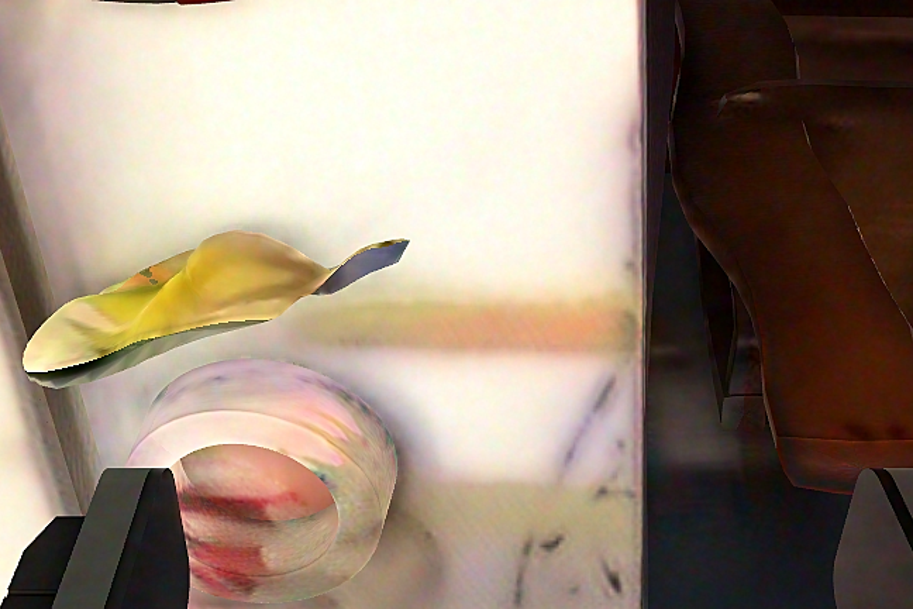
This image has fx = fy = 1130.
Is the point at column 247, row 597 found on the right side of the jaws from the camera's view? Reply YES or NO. NO
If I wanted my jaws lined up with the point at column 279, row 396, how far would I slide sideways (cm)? Left 7.2 cm
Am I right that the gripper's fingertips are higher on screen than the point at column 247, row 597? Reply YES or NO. YES
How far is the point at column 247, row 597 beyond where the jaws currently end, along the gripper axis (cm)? 23.4 cm
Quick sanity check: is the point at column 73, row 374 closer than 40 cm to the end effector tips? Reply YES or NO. YES
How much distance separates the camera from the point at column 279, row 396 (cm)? 44.0 cm
